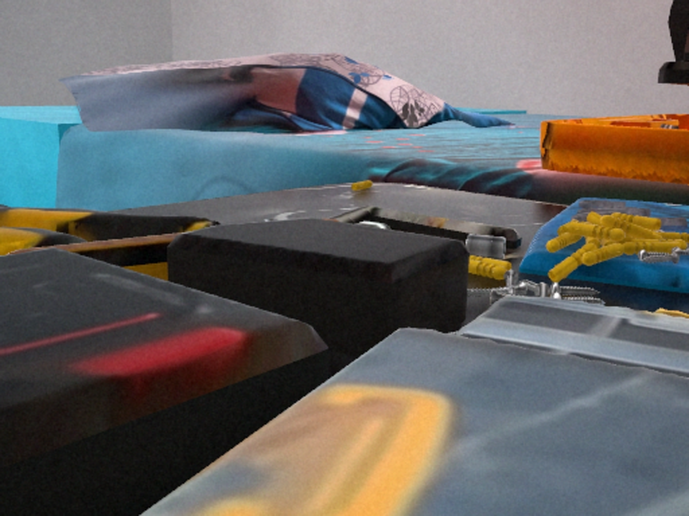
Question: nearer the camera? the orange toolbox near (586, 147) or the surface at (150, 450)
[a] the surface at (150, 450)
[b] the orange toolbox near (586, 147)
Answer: [a] the surface at (150, 450)

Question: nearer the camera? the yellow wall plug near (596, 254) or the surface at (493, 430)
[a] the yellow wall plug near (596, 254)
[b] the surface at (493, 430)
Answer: [b] the surface at (493, 430)

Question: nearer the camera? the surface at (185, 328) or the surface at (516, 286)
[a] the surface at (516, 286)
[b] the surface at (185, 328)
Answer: [b] the surface at (185, 328)

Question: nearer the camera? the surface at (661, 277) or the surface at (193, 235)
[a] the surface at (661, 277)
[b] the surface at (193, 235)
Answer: [b] the surface at (193, 235)

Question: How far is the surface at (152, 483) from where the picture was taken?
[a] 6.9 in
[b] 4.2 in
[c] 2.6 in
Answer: [b] 4.2 in

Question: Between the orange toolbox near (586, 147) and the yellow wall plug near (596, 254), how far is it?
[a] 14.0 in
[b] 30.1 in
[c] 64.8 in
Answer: [a] 14.0 in

